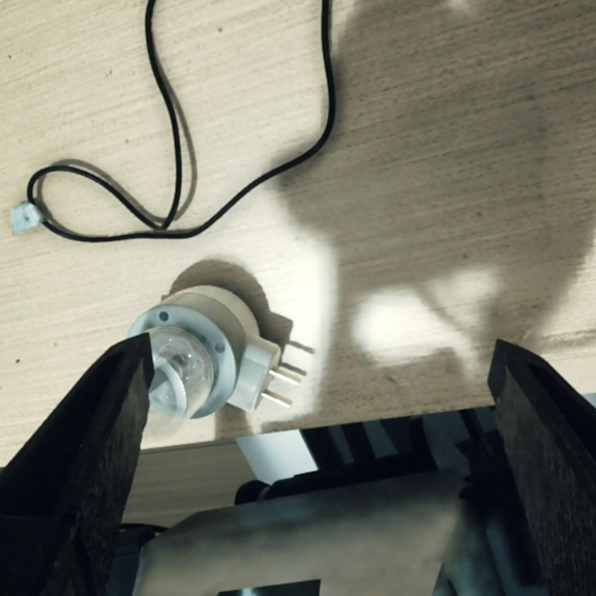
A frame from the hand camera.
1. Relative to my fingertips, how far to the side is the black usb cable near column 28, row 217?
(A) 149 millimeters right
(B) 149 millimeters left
(B)
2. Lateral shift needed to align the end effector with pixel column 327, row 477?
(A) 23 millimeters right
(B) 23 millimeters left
(A)
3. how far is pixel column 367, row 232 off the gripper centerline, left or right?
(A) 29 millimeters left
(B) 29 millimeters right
(B)
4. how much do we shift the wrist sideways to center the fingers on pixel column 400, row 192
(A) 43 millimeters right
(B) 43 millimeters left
(A)
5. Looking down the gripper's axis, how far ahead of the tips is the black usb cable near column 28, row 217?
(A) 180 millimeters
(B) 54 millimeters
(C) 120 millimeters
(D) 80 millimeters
(A)
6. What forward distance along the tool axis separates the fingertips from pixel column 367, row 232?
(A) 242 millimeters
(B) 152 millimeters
(B)
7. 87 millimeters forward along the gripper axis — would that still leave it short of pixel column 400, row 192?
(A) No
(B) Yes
(B)
